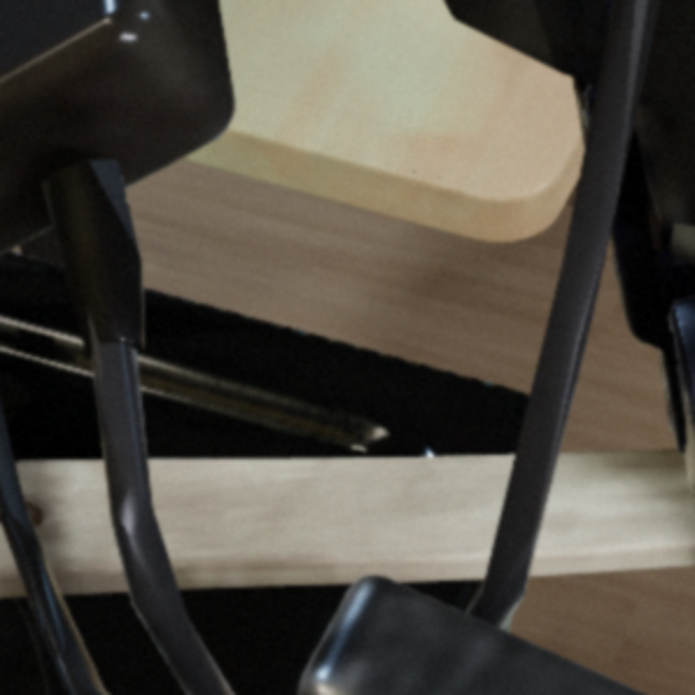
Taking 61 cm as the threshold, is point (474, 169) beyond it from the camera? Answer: yep
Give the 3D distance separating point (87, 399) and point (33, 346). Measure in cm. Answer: 1.8 cm
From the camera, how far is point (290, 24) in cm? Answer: 106.0 cm
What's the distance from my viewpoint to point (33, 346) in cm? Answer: 74.8 cm
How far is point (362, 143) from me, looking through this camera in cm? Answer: 102.1 cm
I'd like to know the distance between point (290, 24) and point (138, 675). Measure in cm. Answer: 40.9 cm
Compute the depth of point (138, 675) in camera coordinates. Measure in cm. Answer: 68.5 cm
